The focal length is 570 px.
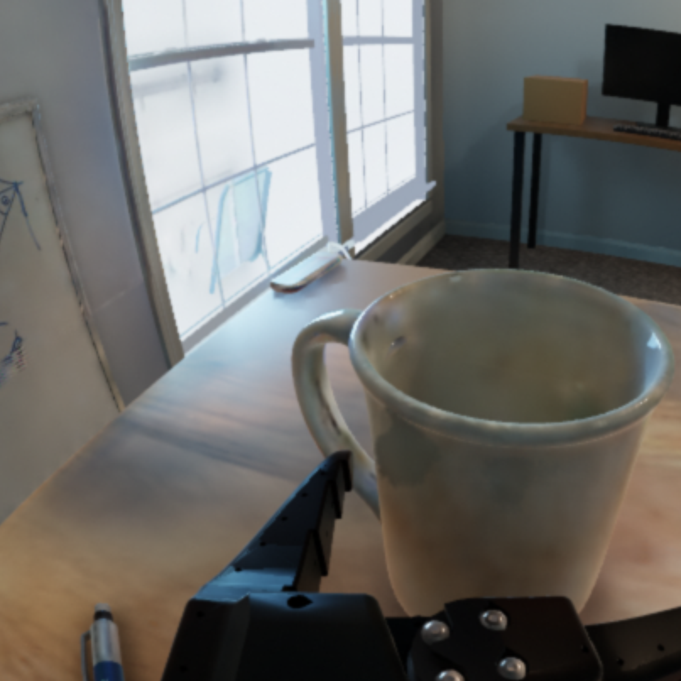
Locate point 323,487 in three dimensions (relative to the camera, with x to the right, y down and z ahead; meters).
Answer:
(-0.005, 0.037, 0.141)

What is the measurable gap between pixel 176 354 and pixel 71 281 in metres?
0.38

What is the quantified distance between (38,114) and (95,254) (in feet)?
1.03

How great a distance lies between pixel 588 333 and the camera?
0.15 metres

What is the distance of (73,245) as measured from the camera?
101.1 cm

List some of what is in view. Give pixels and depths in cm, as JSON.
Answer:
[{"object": "mug", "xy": [556, 370], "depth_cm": 16.7}]

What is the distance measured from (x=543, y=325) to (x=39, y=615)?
21.1 centimetres

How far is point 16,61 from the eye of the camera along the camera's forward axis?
798mm

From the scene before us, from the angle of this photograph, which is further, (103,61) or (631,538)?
(103,61)

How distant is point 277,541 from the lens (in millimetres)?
123

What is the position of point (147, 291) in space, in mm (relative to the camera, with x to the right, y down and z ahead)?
(-431, -113, 1214)

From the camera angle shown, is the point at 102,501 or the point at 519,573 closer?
the point at 519,573

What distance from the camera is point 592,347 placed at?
6.04 inches

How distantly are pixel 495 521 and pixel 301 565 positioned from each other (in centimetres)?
4.4

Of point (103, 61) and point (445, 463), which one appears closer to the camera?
point (445, 463)

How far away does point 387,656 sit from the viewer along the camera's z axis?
0.256 ft

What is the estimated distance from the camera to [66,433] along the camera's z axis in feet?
3.29

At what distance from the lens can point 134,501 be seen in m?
0.23
